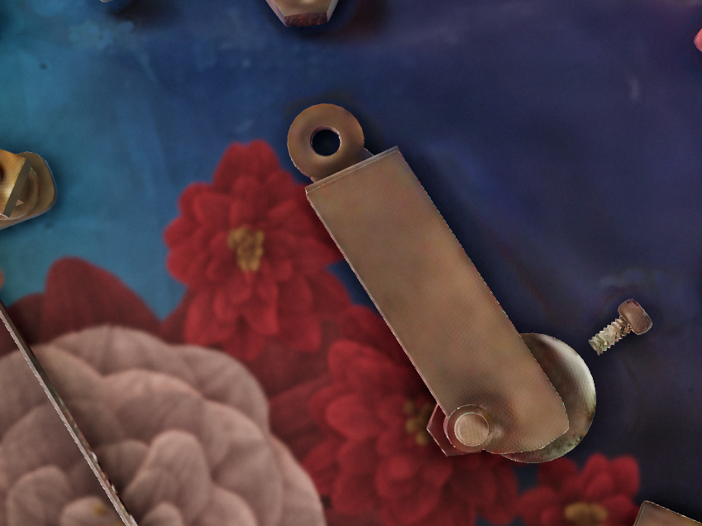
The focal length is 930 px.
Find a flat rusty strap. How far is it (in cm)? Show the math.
Location: (445, 297)
Opposite edges: (287, 147), (557, 457)
Apparent size = sqrt((557 - 287)^2 + (457 - 147)^2) = 411 px
Physical size: about 9.3 cm
Distance from the camera = focal length * physical size / apparent size = 930 * 9.3 / 411 = 21.0 cm
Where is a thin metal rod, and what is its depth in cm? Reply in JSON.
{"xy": [100, 471], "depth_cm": 20.7}
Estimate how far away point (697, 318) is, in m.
0.22
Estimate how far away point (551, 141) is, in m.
0.22
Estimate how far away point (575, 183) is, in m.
0.22
